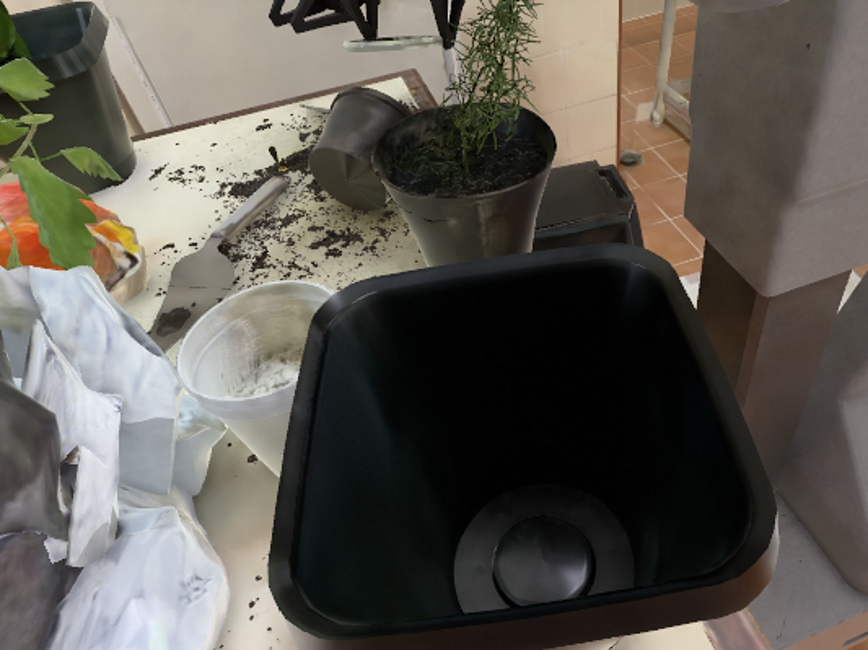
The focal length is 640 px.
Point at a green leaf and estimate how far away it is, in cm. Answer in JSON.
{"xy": [92, 162], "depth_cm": 42.0}
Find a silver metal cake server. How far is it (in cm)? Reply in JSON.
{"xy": [202, 281], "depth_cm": 55.7}
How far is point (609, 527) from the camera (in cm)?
34.9
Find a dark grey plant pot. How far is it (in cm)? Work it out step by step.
Location: (463, 166)
Edges: (378, 140), (547, 124)
Apparent size = sqrt((547 - 378)^2 + (140 - 124)^2) = 170 px
Real size: about 13.0 cm
Distance = focal length * real size / apparent size = 640 * 13.0 / 170 = 48.9 cm
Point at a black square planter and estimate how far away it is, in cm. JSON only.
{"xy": [570, 416], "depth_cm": 34.6}
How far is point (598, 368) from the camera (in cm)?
32.9
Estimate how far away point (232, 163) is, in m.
0.712
